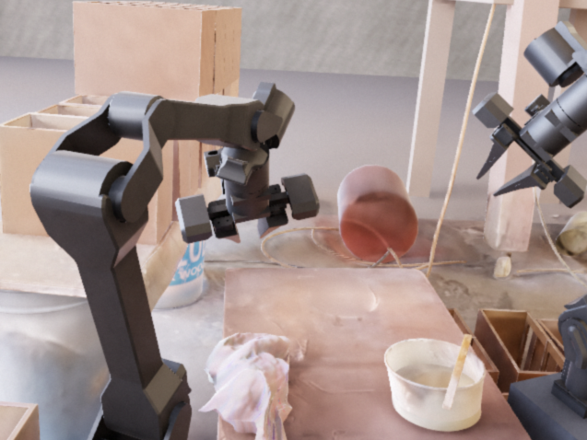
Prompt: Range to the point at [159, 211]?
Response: 113 cm

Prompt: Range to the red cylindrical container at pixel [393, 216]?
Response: 211 cm

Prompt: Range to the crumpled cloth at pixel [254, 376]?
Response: 78 cm

